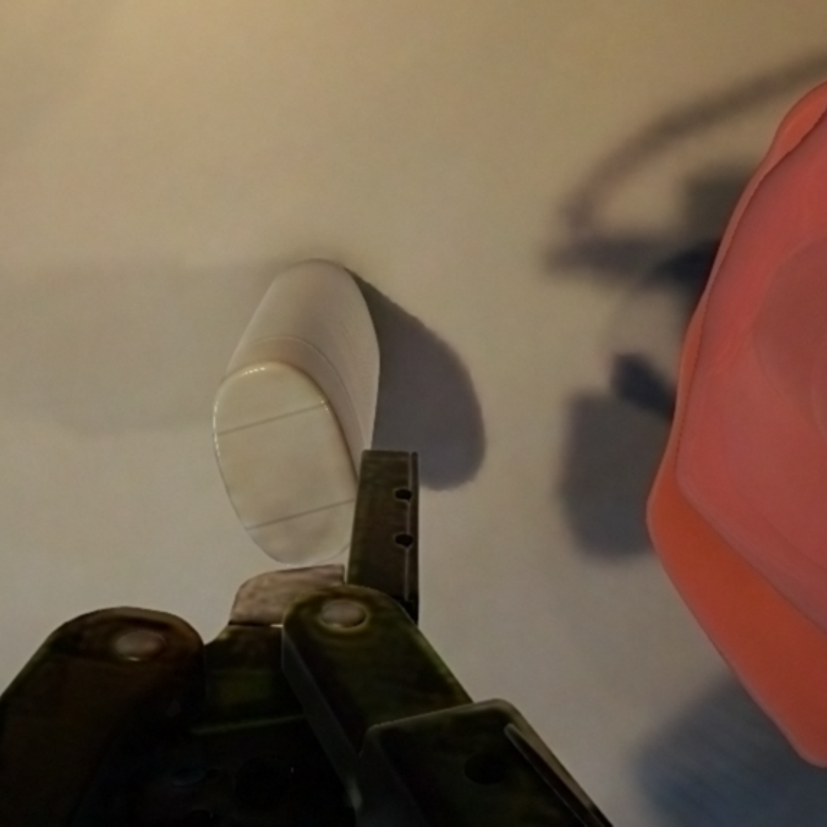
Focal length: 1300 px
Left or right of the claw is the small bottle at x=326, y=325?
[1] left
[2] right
1
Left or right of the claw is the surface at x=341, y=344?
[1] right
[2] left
2
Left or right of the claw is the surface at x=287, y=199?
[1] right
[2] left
2
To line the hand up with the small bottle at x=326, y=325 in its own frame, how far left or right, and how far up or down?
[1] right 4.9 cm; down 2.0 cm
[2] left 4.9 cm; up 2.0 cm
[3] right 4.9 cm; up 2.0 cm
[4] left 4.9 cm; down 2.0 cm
4
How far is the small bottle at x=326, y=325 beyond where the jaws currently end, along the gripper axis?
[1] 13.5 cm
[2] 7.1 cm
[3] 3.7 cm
1
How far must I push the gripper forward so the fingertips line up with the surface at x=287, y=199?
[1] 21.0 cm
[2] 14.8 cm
1
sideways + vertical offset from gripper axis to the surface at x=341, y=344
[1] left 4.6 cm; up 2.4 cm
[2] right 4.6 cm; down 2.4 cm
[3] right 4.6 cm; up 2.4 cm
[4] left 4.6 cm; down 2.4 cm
4
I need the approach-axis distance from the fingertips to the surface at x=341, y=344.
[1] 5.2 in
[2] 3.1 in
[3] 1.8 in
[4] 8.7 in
1
